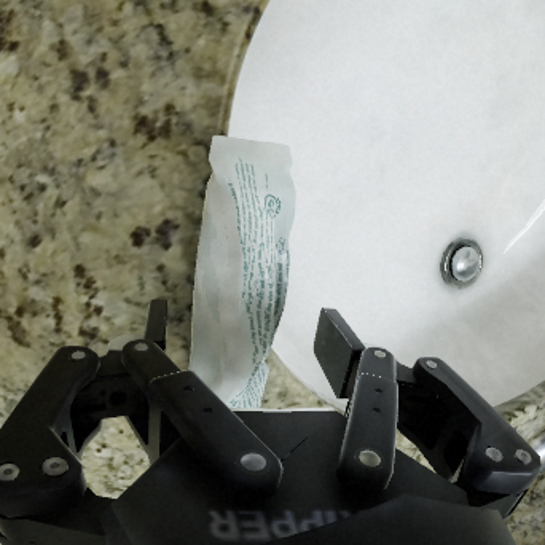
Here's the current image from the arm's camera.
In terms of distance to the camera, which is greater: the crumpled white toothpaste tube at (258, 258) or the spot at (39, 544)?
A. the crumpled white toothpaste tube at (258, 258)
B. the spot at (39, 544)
A
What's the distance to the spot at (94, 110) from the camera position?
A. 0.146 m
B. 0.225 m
A
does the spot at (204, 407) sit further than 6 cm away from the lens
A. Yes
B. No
A
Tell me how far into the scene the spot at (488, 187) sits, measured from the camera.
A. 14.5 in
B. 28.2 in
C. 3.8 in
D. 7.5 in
A
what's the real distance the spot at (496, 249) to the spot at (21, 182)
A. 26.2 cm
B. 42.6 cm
B
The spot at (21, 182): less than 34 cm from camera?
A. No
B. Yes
B
